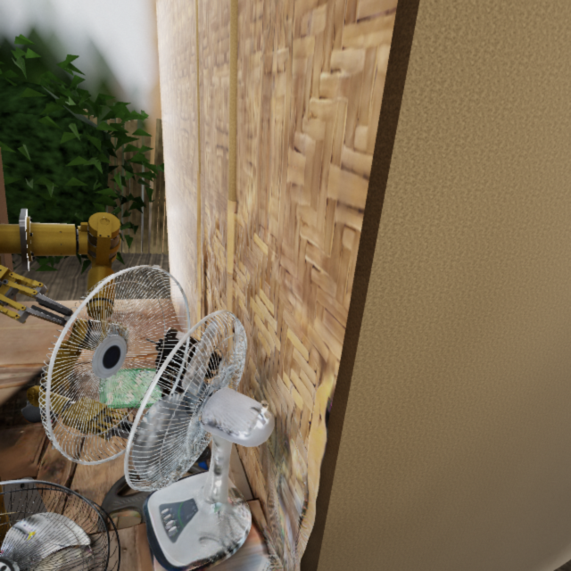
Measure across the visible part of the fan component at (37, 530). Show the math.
True size ≈ 11.3 cm
Edges: (31, 515), (48, 554)
Size in the image = sqrt((48 - 31)^2 + (554 - 515)^2) = 43 px
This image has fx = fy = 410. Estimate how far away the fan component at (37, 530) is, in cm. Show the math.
Depth = focal length * true size / size in the image = 410 * 11.3 / 43 = 107.7 cm
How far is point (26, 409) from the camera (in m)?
2.174
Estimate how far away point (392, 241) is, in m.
0.650
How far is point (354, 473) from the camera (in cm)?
88.4
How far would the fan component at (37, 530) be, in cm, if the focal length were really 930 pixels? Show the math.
Depth = focal length * true size / size in the image = 930 * 11.3 / 43 = 244.4 cm
